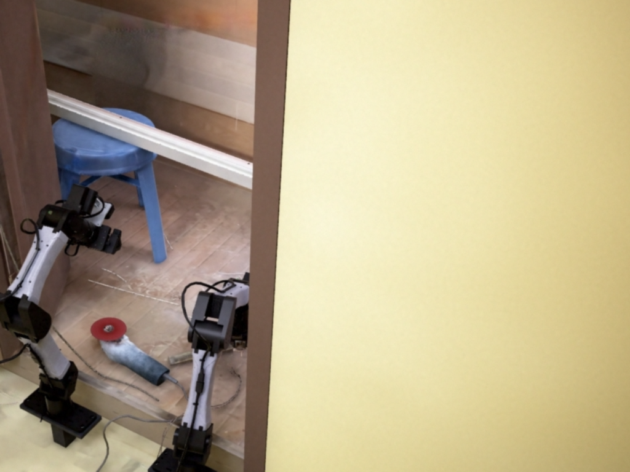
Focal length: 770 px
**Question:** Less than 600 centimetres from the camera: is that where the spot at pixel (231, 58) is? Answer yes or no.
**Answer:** yes

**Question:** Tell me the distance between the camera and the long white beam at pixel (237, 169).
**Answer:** ~227 centimetres

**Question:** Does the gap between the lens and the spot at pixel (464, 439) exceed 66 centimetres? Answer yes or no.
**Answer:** yes

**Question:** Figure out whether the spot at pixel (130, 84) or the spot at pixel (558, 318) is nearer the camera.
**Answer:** the spot at pixel (558, 318)

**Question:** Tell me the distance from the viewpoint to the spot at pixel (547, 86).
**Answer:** ~108 centimetres

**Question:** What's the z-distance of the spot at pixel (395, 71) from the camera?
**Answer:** ~117 centimetres

